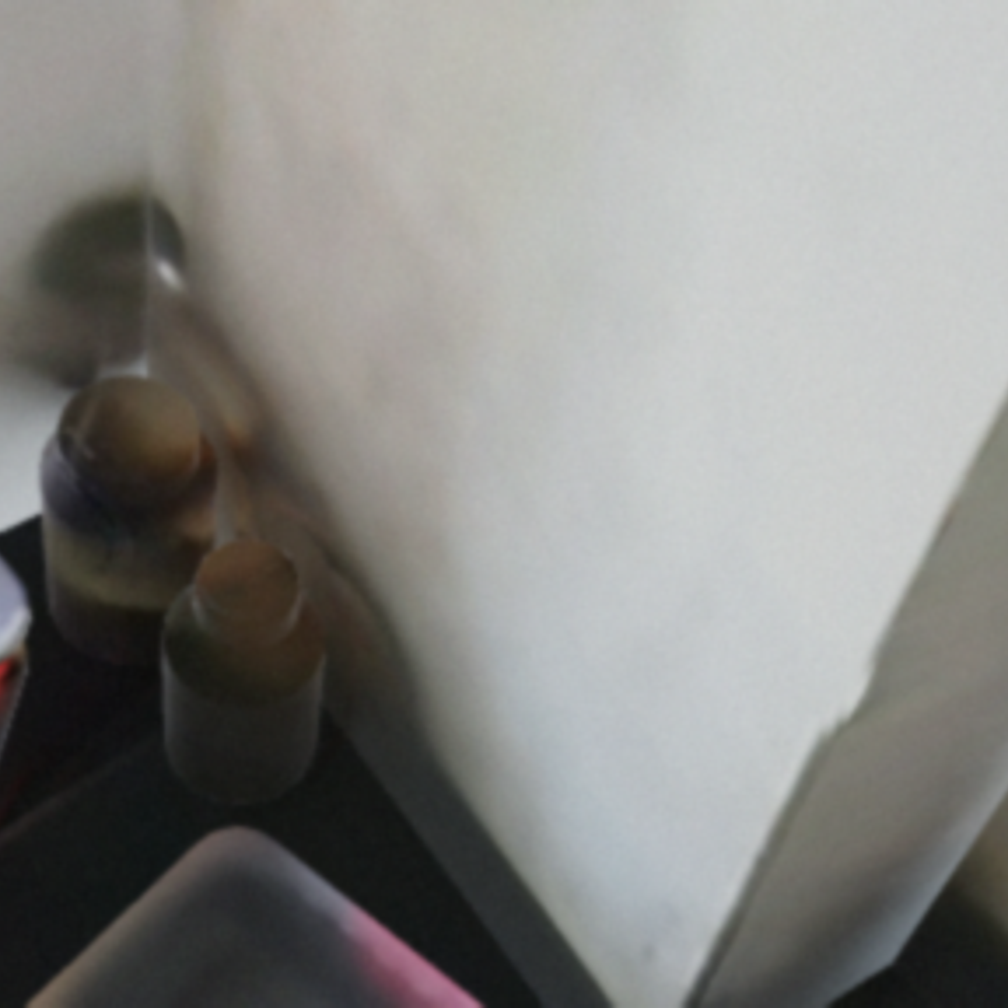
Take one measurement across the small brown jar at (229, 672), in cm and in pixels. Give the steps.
True size ≈ 6.1 cm
Opposite edges: (164, 672), (322, 672)
Size in pixels = 322 - 164 = 158 px
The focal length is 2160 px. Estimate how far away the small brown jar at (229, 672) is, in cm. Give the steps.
Distance from the camera = focal length × true size / size in pixels = 2160 × 6.1 / 158 = 83.4 cm
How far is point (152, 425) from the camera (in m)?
0.85
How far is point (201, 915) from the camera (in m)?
0.82
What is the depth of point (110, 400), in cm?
85.2
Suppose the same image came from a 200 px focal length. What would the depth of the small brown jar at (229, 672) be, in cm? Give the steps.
Distance from the camera = focal length × true size / size in pixels = 200 × 6.1 / 158 = 7.7 cm
